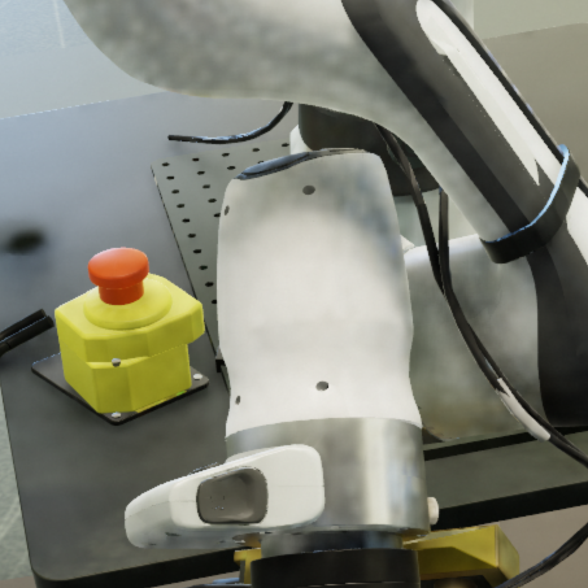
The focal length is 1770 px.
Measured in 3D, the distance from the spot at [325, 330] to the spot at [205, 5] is six inches.
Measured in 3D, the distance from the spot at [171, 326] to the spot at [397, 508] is seventeen inches.
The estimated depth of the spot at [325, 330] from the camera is thirty inches.
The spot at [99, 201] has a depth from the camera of fifty-six inches.
